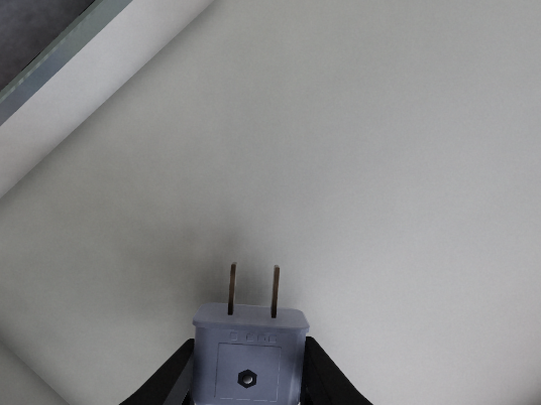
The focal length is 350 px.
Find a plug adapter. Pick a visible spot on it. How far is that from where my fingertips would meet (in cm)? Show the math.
Where the fingertips would meet: at (249, 352), depth ~ 11.2 cm
Plug adapter: at (259, 348), depth ~ 9.7 cm
Forward = object depth - fingertip depth = 9.7 - 11.2 = -1.5 cm
Right of the fingertips ~ 0.3 cm
Down from the fingertips ~ -0.6 cm
Distance = sqrt(forward**2 + right**2 + down**2) = sqrt((-1.5)**2 + 0.3**2 + (-0.6)**2) = 1.6 cm
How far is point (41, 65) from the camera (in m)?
0.077
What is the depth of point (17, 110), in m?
0.084
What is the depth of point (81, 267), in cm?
12.4
